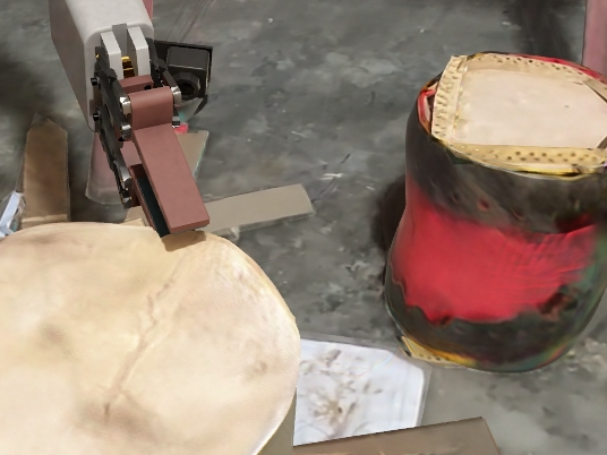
Of the cardboard strip at (282, 207) and point (460, 67), the one farther from the camera is the cardboard strip at (282, 207).
The 3D distance between the cardboard strip at (282, 207) and point (46, 103) comes to 13 inches.
Point (399, 355) sits 36 inches from the camera.
Comparing how far point (228, 93) and point (450, 386) are from the camera, the farther is point (228, 93).
Point (46, 103) and point (296, 367) differ in depth, and the closer of them is point (296, 367).
Measured point to point, point (399, 355) and point (450, 386) are 2 inches apart.
